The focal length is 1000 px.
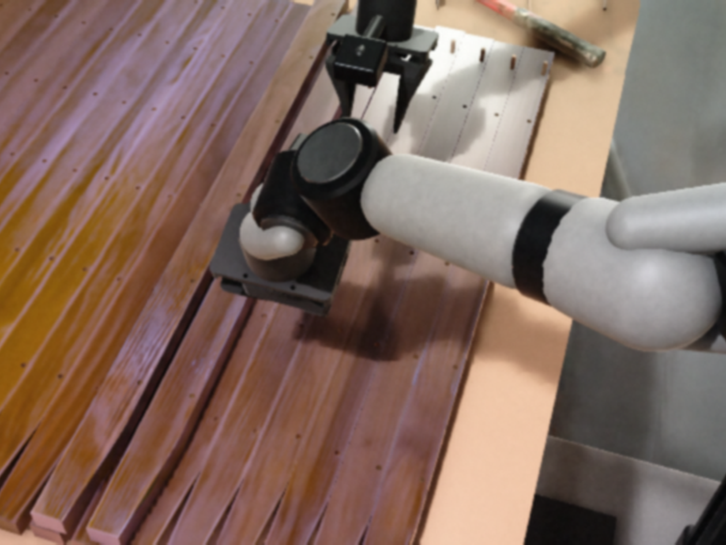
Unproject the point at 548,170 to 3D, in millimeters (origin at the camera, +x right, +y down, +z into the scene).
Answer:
(219, -120, 1187)

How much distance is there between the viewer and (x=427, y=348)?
38.67 inches

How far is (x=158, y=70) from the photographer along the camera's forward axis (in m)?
1.252

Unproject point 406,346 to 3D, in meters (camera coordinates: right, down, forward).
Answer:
(0.043, 0.073, 0.983)

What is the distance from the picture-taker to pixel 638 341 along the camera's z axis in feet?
1.665

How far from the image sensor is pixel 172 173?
3.711 feet

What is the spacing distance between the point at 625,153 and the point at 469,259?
2045mm

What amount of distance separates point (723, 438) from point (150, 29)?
1.352 metres

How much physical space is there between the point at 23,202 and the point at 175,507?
42.1 cm

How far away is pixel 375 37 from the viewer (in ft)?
3.060

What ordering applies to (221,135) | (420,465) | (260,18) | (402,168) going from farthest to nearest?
(260,18), (221,135), (420,465), (402,168)

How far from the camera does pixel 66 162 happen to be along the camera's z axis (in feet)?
3.732

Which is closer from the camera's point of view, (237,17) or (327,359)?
(327,359)

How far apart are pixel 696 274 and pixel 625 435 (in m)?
1.553

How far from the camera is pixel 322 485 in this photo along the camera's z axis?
2.887 ft

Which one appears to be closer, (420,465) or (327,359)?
(420,465)

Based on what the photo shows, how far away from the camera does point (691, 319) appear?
0.494 metres

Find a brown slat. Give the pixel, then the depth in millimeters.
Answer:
(377, 293), 1026 millimeters
